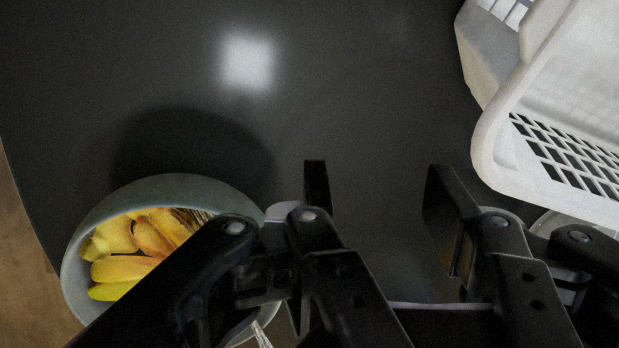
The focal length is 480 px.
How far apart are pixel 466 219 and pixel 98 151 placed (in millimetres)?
270

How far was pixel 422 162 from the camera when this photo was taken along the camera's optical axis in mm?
361

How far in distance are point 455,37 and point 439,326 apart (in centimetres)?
25.5

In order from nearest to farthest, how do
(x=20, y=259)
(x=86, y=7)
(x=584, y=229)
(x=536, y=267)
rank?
1. (x=536, y=267)
2. (x=584, y=229)
3. (x=86, y=7)
4. (x=20, y=259)

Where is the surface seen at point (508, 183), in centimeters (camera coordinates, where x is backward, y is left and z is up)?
(-23.0, -9.4, -0.4)

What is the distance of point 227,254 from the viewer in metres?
0.11

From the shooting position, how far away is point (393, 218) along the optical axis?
0.39m

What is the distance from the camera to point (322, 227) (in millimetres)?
118

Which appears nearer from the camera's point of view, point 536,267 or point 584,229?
point 536,267

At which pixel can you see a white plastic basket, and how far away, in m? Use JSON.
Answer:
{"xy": [578, 63], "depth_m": 0.326}

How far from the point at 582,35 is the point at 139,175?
12.29 inches

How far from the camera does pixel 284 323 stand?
0.45 meters

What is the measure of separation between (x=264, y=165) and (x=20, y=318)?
1.45m

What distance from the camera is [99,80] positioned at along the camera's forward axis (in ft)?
0.99

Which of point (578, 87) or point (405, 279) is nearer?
point (578, 87)

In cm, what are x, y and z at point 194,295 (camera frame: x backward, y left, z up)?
(-9.8, 2.3, -2.5)

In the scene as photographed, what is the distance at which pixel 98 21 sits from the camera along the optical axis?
28.2cm

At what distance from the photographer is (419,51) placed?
0.31m
